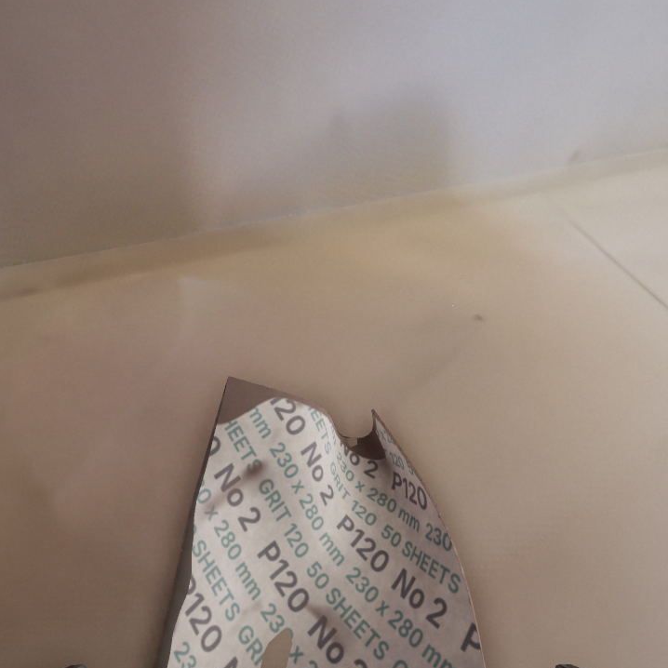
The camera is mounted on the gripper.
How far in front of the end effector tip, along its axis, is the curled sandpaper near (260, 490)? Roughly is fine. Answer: 5 cm
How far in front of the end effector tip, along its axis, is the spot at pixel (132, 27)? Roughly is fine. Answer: 5 cm
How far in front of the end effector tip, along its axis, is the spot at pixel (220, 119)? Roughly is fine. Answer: 9 cm
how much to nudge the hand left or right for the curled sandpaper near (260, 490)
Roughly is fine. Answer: Left by 2 cm
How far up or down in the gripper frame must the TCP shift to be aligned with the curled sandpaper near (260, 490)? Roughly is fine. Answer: Up by 3 cm
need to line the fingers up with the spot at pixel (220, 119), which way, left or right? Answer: Left
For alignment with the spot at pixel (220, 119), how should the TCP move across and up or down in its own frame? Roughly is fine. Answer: Left by 4 cm, up by 19 cm
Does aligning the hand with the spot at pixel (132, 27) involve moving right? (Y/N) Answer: N
